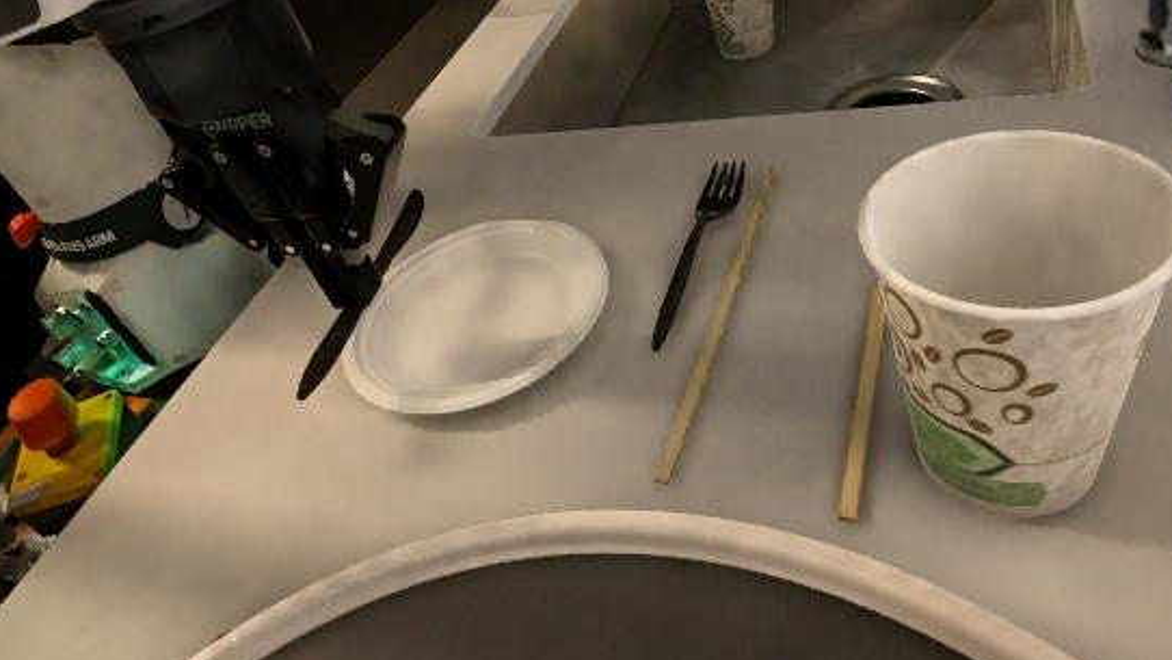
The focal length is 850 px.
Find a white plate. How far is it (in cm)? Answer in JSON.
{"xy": [504, 321], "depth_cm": 46.4}
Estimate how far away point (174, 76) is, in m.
0.328
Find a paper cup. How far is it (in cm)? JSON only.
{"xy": [736, 18], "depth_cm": 93.5}
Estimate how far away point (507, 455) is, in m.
0.391
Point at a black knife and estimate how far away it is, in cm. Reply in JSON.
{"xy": [336, 345], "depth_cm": 40.9}
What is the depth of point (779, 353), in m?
0.390
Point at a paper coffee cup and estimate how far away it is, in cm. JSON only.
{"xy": [1013, 330], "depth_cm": 23.2}
